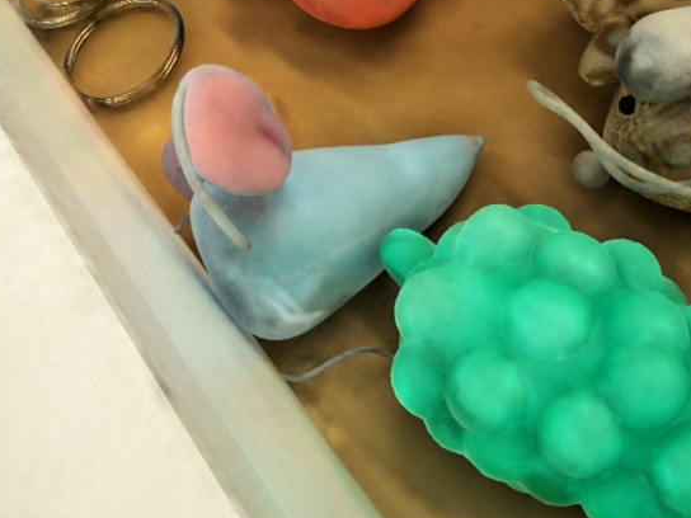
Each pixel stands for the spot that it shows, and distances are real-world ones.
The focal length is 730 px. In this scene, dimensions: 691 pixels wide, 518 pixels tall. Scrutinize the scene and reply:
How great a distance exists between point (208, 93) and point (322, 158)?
3.5 centimetres

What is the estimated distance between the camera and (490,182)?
0.486 feet

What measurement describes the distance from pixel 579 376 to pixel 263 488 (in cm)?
6.5

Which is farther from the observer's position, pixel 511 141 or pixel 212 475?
pixel 511 141

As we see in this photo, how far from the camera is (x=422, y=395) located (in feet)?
0.35

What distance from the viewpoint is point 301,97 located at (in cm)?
17.5

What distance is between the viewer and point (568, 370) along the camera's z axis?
0.10 meters

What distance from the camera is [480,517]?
125 millimetres

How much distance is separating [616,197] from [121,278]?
4.39 inches

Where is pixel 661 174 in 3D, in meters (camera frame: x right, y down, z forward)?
(0.053, -0.014, 0.118)

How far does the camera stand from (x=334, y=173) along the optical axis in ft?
0.43

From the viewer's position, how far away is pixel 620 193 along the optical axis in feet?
0.45

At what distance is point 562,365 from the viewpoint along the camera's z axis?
98 mm

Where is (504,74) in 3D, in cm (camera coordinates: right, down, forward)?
(3.5, -4.1, 15.6)

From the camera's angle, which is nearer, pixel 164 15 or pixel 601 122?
pixel 601 122
